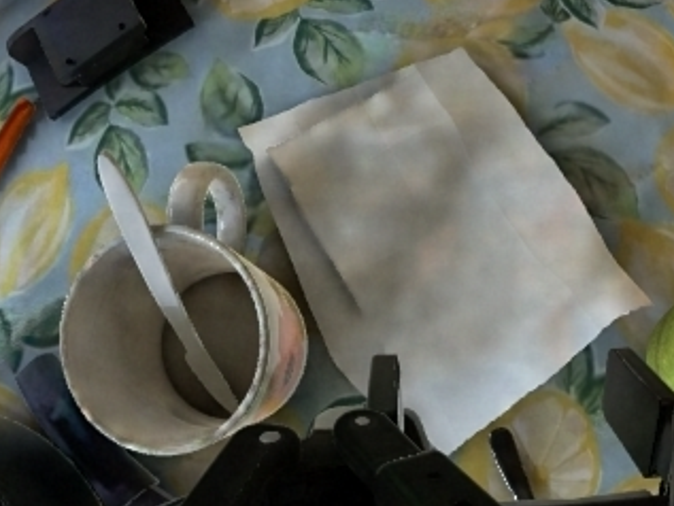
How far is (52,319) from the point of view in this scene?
314mm

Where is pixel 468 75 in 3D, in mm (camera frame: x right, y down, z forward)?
(70, -98, 310)

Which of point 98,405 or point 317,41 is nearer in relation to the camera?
point 98,405

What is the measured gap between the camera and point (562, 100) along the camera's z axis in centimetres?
30.8

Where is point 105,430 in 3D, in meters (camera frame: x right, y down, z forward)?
(-0.086, 0.063, 0.200)

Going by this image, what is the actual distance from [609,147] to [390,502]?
0.891 ft

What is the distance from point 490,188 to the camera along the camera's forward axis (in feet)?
0.948

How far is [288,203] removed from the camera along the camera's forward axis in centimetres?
29.3

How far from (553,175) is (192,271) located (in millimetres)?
183

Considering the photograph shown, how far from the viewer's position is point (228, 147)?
32.0 centimetres

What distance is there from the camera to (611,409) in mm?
150

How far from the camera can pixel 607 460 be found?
0.893 ft

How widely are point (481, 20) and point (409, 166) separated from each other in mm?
107

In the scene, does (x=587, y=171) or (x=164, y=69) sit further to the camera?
(x=164, y=69)

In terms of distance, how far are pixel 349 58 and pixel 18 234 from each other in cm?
22.0

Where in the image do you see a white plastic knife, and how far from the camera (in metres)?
(203, 368), 0.260 metres

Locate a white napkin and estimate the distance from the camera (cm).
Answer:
(383,228), 29.2 cm

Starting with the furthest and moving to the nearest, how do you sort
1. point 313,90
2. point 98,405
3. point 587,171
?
1. point 313,90
2. point 587,171
3. point 98,405

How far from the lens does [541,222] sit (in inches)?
10.85
